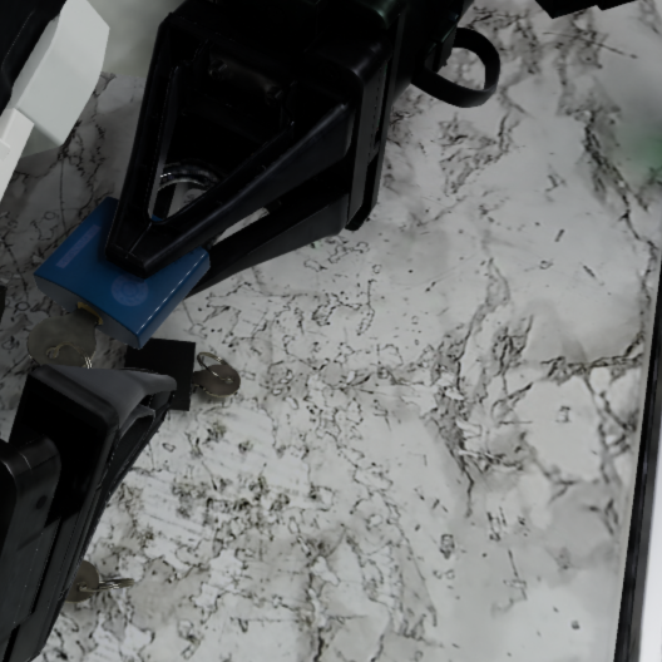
<question>How far is the silver key at pixel (80, 354) from me, looking through this camera? Use a full sentence.</question>
<answer>The range from the camera to the silver key at pixel (80, 354) is 277 millimetres.</answer>
<question>Depth ordering question: the point at (336, 364) in front of the point at (221, 211) relative to the camera?</question>
<answer>no</answer>
<question>I want the depth gap: how far behind the point at (50, 529) is the point at (448, 552)? Use a full sentence.</question>
<answer>Relative to the point at (50, 529), the point at (448, 552) is further back by 206 millimetres.</answer>
<question>Give the depth of the point at (660, 35) relative to the camera. Use a full sentence.</question>
<answer>The point at (660, 35) is at a depth of 718 millimetres.</answer>
<question>From the silver key at pixel (80, 354), how far is the point at (221, 211)? Use a full sentence.</question>
<answer>The distance of the silver key at pixel (80, 354) from the point at (221, 211) is about 57 millimetres.</answer>
